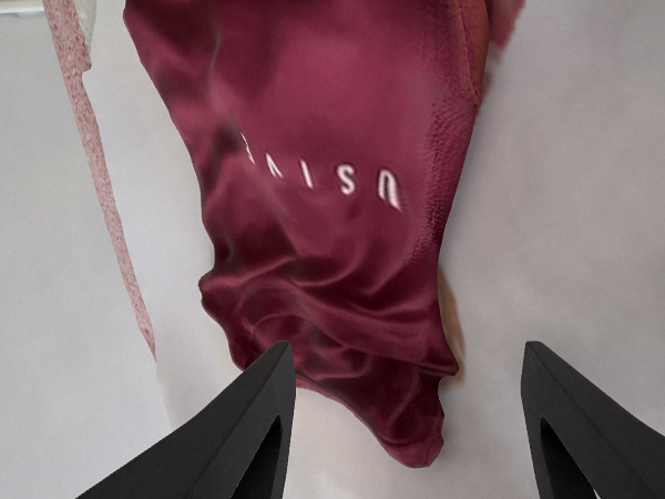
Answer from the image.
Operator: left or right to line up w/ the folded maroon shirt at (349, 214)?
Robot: Left.
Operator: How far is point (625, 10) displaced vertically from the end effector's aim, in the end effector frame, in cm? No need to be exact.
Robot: Up by 7 cm.
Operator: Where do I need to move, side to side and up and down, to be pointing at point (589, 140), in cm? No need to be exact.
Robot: Right by 4 cm / up by 4 cm.
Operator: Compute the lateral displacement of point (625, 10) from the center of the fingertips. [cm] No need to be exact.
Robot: Right by 5 cm.
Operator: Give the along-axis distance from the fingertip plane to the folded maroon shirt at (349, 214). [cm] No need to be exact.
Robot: 6 cm.
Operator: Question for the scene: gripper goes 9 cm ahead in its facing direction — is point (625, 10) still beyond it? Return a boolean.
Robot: False
